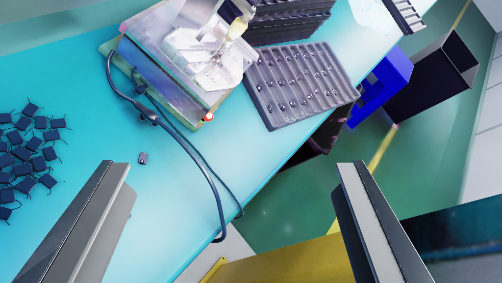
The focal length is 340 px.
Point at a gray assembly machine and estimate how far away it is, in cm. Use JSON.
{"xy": [181, 59], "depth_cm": 51.2}
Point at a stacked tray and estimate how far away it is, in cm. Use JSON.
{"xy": [312, 16], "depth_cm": 82.4}
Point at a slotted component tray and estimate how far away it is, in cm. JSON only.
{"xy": [322, 82], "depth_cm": 86.2}
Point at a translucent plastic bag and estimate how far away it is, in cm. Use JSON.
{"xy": [370, 12], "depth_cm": 117.5}
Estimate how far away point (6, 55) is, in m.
0.463
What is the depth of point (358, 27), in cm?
114.6
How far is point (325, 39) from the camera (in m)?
0.985
